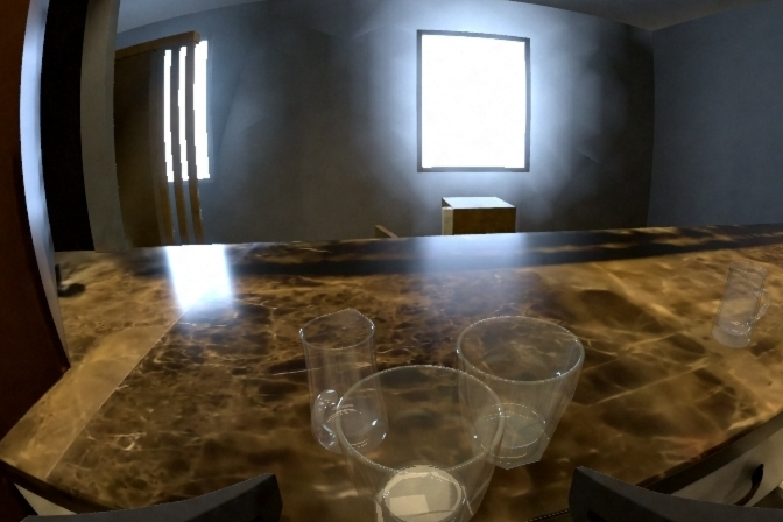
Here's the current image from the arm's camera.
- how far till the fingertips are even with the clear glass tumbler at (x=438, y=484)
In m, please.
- 0.034 m.
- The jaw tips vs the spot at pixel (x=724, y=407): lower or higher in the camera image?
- Lower.
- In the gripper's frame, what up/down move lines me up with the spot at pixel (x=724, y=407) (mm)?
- Down by 76 mm.
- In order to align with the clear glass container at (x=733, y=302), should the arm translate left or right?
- Right.
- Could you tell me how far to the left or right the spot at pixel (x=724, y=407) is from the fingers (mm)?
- Right by 254 mm.
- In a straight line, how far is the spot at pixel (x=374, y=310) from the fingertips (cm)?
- 36.2 cm.
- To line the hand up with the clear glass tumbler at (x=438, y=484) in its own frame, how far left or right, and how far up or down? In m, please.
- Right by 0.005 m / down by 0.023 m.
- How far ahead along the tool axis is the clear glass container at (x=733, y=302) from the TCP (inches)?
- 8.6 in.
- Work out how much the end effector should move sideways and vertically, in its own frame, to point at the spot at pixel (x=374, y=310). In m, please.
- Left by 0.067 m / down by 0.027 m.
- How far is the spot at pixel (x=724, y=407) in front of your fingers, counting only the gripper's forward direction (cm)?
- 13.6 cm.
